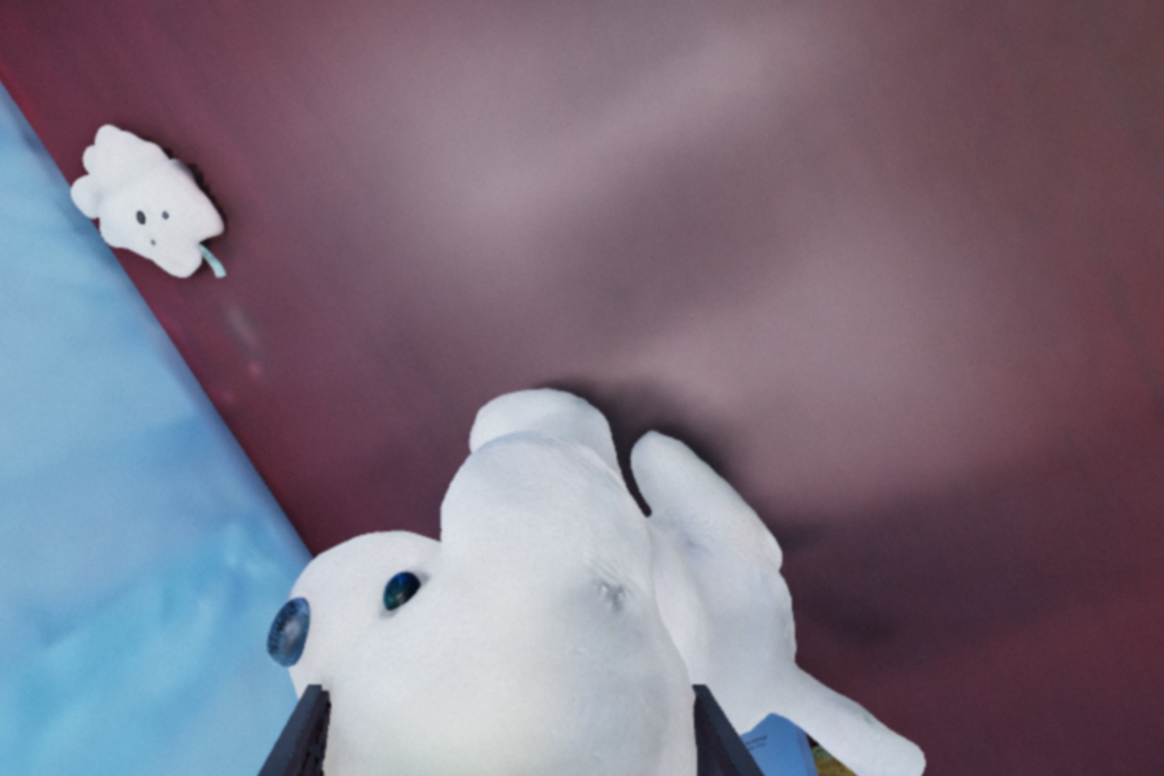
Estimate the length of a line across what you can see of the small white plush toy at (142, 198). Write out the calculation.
Physical size: about 6.7 cm
Opposite edges: (88, 173), (217, 234)
Size in pixels = sqrt((217 - 88)^2 + (234 - 173)^2) = 143 px
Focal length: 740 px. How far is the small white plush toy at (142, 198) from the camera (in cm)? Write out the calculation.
Distance from the camera = focal length * physical size / size in pixels = 740 * 6.7 / 143 = 34.7 cm
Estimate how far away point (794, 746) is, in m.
0.303
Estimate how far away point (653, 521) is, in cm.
29.0
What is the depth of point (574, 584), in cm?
15.7
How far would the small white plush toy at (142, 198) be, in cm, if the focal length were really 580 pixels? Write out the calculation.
Distance from the camera = focal length * physical size / size in pixels = 580 * 6.7 / 143 = 27.2 cm
